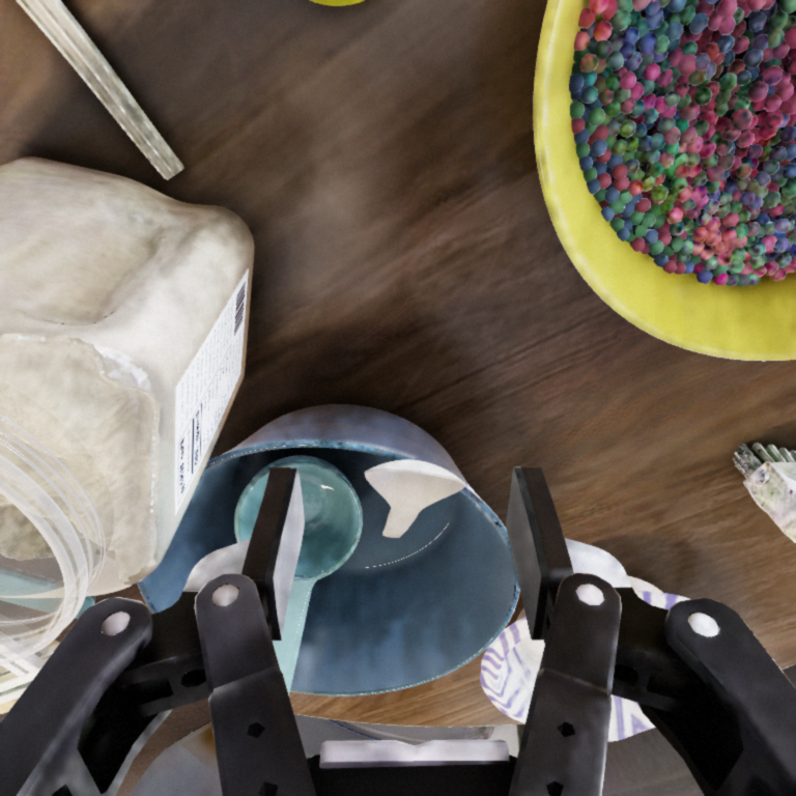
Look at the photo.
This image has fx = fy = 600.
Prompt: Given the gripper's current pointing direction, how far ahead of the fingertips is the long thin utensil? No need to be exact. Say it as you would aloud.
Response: Twelve centimetres

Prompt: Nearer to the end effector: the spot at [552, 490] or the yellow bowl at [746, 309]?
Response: The yellow bowl at [746, 309]

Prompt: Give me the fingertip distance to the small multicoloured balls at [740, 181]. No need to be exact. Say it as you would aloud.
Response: Sixteen centimetres

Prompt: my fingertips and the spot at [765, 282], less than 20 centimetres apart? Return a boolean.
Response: True

